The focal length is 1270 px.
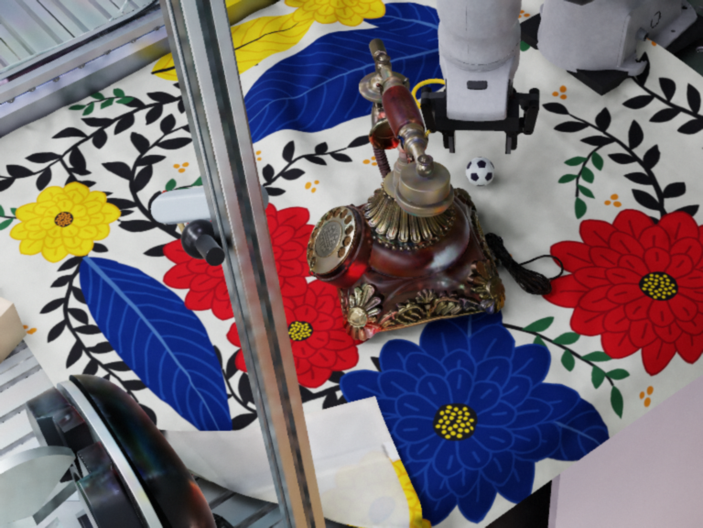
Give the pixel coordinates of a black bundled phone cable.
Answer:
[539, 289]

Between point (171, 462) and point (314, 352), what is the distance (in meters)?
0.381

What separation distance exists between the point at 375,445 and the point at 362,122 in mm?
507

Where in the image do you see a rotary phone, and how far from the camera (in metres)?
[370, 269], 1.411 metres

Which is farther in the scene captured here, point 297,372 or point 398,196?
point 297,372

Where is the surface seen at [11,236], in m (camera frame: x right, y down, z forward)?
(-0.424, -0.035, 1.581)

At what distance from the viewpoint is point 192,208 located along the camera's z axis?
0.945 metres

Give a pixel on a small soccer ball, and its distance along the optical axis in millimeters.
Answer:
(474, 171), 1562 millimeters

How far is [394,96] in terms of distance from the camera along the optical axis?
131.5 centimetres

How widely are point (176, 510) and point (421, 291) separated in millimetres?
454

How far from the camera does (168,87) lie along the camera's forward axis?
175.5 centimetres

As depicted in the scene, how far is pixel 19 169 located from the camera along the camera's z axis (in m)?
1.664

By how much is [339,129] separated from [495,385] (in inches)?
18.09

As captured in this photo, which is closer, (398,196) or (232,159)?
(232,159)

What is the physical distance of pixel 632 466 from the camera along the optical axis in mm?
1588

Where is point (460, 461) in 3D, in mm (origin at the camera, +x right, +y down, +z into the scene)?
(113, 204, 1314)

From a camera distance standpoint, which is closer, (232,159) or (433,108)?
(232,159)

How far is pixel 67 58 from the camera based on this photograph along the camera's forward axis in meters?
1.705

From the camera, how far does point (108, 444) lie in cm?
104.5

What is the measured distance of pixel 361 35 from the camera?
180.2 cm
